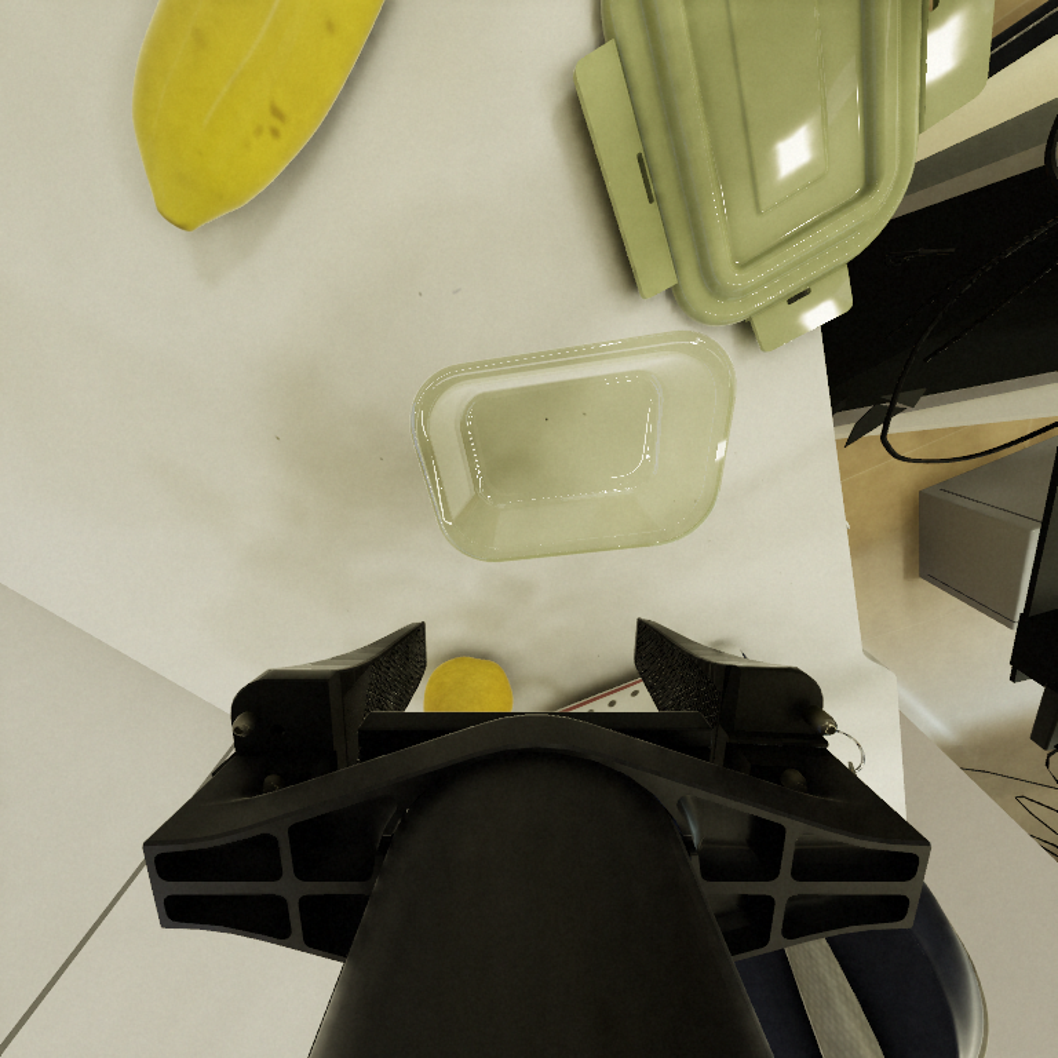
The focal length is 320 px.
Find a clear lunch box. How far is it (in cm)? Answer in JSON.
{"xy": [621, 429], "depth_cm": 18.3}
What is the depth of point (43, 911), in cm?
21.3
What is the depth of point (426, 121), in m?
0.129
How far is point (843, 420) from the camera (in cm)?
65.2
